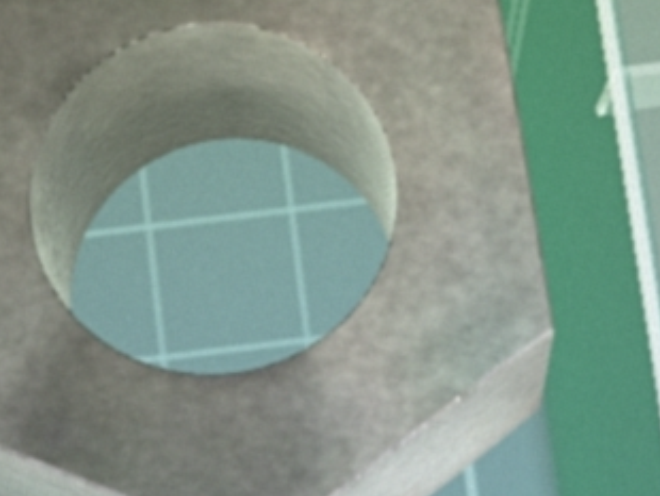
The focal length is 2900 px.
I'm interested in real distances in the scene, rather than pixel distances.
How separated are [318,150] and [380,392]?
6.7 cm

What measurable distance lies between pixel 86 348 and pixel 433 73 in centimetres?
6.1

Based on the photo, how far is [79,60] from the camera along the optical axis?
40.1 centimetres

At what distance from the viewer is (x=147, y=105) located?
42.6 centimetres

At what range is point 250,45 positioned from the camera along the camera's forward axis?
409 millimetres

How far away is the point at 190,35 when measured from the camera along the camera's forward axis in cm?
40.5

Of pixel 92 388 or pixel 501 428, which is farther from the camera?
pixel 501 428

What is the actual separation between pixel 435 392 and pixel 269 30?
5.6cm

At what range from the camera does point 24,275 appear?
392 millimetres

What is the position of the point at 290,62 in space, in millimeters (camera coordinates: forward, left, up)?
(411, 6, 26)

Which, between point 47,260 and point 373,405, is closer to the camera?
point 373,405

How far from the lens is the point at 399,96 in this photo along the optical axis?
39.8 cm

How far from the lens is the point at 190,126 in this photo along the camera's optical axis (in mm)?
441

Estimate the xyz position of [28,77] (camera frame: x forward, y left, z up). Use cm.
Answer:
(40.0, 4.2, 2.3)

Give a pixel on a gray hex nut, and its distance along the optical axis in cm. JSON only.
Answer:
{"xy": [437, 322], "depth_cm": 38.9}

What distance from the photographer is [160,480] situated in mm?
383
